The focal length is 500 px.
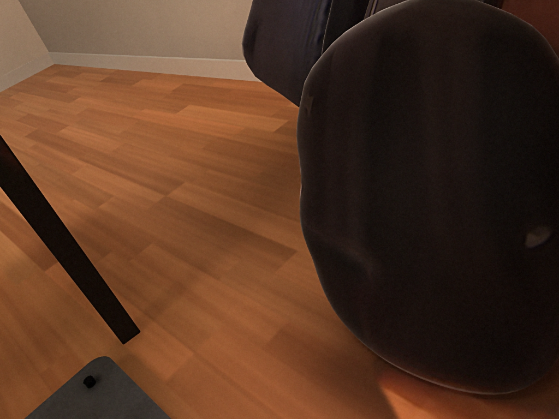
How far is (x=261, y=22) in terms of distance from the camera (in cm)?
82.8

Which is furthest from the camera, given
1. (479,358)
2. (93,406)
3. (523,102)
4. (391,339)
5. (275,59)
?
(275,59)

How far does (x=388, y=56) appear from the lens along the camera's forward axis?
54.0cm

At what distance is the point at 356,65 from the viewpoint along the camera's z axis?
571mm

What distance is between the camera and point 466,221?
18.69 inches

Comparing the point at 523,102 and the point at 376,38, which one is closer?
the point at 523,102

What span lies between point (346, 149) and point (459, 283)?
0.623ft

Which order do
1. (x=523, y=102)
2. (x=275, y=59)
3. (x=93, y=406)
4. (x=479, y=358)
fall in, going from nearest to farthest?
1. (x=523, y=102)
2. (x=479, y=358)
3. (x=93, y=406)
4. (x=275, y=59)

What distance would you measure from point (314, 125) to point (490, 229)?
249 mm

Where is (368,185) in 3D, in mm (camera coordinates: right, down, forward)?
(97, -26, 547)

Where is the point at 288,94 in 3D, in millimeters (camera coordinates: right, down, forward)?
(15, -188, 813)

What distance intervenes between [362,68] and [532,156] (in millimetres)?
210

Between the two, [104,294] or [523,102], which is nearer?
[523,102]

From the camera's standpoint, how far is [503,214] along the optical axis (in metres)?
0.46

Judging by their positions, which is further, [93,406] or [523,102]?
[93,406]

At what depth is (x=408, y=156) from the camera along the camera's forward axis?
0.51 metres

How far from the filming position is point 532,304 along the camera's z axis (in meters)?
0.48

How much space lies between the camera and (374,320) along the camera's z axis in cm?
60.5

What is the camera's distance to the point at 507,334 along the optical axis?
0.50 meters

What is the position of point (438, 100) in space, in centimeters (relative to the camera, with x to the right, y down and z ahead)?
(15.8, -10.9, 49.5)

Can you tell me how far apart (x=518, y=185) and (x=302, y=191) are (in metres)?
0.28

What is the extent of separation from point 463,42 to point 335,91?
6.08 inches

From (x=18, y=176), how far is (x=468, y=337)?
0.60 m
